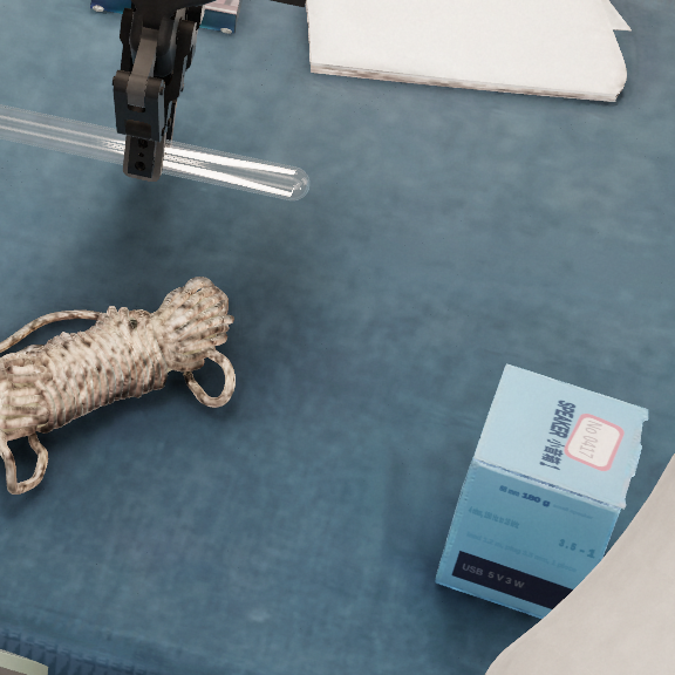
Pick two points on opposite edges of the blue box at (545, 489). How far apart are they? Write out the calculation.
True size ~ 11.0 cm
Edge pixels: (507, 606), (580, 387)
Size in pixels = sqrt((580 - 507)**2 + (606 - 387)**2) = 231 px
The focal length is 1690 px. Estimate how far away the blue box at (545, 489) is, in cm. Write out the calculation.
Depth = focal length * true size / size in pixels = 1690 * 11.0 / 231 = 80.5 cm
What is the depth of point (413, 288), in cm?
97.4
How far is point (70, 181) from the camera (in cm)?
100.6
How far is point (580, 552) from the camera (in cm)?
77.2
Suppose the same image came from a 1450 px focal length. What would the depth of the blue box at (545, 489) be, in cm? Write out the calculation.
Depth = focal length * true size / size in pixels = 1450 * 11.0 / 231 = 69.0 cm
